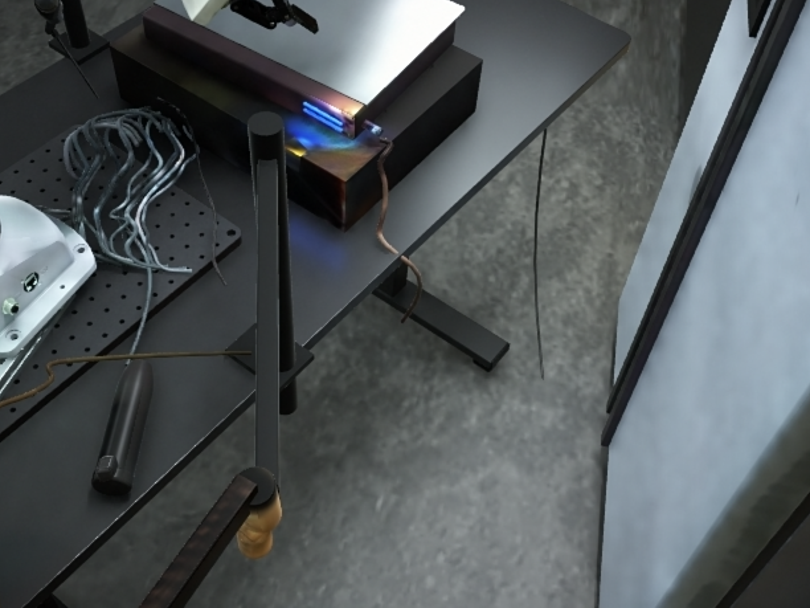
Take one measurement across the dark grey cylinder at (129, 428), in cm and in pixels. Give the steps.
Actual size ≈ 3.8 cm
Opposite edges: (107, 423), (144, 432)
Apparent size = √((144 - 107)² + (432 - 423)²) = 38 px
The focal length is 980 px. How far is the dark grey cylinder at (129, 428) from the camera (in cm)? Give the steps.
Depth = focal length · actual size / apparent size = 980 · 3.8 / 38 = 98.0 cm
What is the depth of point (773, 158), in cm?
110.8
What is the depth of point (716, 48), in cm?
155.5
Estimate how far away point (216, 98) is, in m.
1.244
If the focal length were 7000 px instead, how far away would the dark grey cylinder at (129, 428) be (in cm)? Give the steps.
Depth = focal length · actual size / apparent size = 7000 · 3.8 / 38 = 700.0 cm
